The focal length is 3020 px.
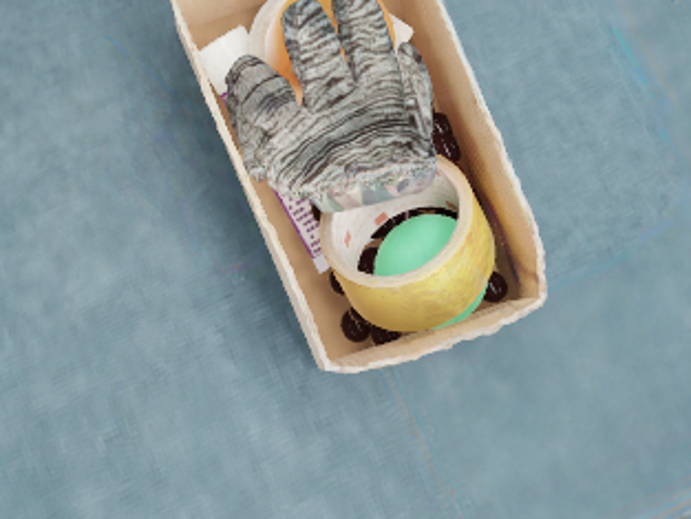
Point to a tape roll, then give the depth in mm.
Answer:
[374, 297], 1650 mm

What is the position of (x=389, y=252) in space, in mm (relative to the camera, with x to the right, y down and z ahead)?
(25, -4, 1682)

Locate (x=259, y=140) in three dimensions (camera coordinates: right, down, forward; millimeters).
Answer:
(-48, -67, 1684)

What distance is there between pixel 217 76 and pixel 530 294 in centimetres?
23.0

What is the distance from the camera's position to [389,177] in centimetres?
163.5

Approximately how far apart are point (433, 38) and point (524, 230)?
12.3 centimetres

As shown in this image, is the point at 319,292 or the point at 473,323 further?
the point at 319,292

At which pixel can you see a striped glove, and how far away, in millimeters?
(380,144), 1647 millimeters

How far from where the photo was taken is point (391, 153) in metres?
1.641

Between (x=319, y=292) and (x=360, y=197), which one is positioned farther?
(x=319, y=292)

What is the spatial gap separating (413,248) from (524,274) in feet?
0.208

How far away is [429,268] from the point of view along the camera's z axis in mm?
1636

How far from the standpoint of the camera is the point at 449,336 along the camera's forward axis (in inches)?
63.76

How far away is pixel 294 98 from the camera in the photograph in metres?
1.689

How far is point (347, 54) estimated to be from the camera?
5.483 feet

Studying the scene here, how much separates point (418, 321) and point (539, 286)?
8.3 cm

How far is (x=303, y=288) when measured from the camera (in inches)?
69.21

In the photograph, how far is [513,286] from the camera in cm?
171.5
